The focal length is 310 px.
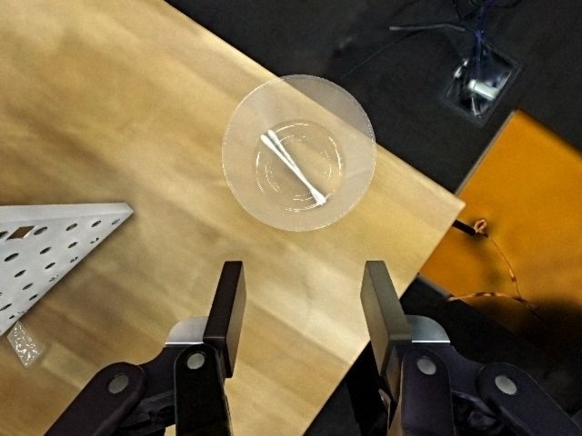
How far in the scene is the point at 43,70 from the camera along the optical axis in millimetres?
270

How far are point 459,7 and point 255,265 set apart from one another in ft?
3.625

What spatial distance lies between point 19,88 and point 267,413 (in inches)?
14.55

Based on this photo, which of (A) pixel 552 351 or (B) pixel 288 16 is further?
(A) pixel 552 351

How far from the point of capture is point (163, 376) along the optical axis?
0.278ft

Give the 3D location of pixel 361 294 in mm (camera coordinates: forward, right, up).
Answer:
(131, 30, -33)

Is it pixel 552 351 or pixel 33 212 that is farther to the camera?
pixel 552 351

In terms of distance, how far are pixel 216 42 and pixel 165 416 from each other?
10.83 inches

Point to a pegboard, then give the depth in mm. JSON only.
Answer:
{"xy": [25, 290], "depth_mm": 245}

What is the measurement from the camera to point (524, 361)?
1.040 m

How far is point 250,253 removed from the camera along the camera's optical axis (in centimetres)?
27.9

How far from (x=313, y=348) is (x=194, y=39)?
29.4 cm

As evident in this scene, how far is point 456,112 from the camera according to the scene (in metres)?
0.981

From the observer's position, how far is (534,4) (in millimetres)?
951

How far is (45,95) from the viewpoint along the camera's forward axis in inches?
10.70

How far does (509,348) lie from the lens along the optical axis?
1.037 metres

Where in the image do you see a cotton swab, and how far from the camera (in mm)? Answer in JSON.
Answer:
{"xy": [322, 199], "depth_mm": 258}

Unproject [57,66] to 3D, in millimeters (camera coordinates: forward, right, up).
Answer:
(270, -204, 132)

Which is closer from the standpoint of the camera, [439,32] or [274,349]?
[274,349]
